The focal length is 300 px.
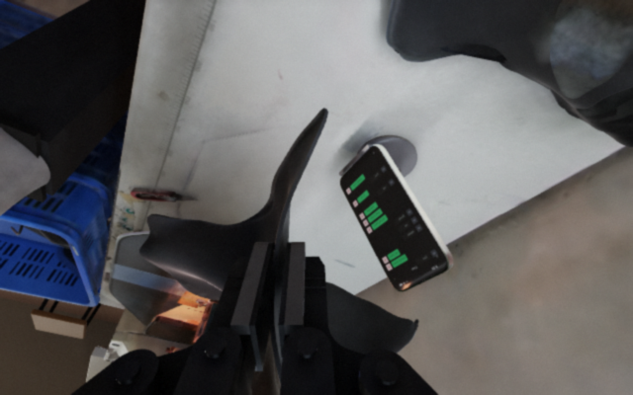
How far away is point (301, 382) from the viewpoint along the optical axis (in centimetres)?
6.7

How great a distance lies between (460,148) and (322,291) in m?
0.365

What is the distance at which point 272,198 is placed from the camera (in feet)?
0.536

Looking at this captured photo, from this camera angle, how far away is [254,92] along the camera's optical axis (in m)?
0.353

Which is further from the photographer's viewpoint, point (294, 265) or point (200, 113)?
point (200, 113)

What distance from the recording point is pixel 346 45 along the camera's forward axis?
12.14 inches

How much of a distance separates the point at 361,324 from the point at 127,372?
0.597 ft

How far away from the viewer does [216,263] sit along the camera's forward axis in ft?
0.593

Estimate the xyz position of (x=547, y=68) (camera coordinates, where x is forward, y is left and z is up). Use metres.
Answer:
(0.261, -0.199, 0.111)

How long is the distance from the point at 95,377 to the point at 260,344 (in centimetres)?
3.9

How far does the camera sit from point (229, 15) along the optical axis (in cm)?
29.4

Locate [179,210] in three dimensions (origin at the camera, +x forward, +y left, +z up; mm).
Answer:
(533, 241, -24)

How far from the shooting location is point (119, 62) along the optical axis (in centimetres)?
58.9

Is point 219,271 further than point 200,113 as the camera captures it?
No

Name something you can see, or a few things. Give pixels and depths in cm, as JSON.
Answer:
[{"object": "phone stand", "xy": [404, 150], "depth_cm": 39.3}, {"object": "smartphone", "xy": [422, 257], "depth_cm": 31.2}]

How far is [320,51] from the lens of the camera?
12.38 inches

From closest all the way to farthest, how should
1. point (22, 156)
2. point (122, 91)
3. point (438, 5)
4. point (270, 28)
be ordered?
point (438, 5), point (270, 28), point (22, 156), point (122, 91)

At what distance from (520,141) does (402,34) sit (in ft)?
0.729
